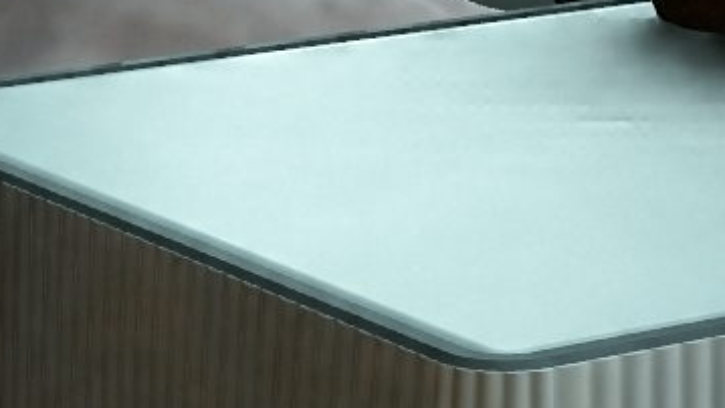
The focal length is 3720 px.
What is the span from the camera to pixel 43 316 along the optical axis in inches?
28.85

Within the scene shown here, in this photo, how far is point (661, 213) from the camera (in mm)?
706

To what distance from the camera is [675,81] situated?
82.8 centimetres

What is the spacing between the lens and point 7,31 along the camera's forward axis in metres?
1.277

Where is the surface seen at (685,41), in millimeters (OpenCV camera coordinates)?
(76, -38, 875)

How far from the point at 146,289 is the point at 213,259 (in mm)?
24

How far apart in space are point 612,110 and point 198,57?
113 millimetres

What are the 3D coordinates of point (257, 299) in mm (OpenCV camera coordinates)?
(-19, 17, 659)

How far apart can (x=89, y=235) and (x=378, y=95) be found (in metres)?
0.123

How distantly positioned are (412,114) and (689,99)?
0.061 meters

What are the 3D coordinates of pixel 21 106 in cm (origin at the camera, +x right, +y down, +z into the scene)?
(-7.5, -2.1, 81.5)

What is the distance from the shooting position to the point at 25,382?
29.18 inches

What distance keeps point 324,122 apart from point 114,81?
0.068 metres

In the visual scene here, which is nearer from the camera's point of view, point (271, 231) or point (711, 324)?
point (711, 324)

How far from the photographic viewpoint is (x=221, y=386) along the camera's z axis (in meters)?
0.672

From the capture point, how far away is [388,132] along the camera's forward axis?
30.77 inches

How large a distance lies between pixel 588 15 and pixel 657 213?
20.9 cm

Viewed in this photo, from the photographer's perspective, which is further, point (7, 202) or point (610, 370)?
point (7, 202)

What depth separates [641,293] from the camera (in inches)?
25.50

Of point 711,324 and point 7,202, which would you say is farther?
point 7,202

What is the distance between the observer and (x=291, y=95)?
821mm
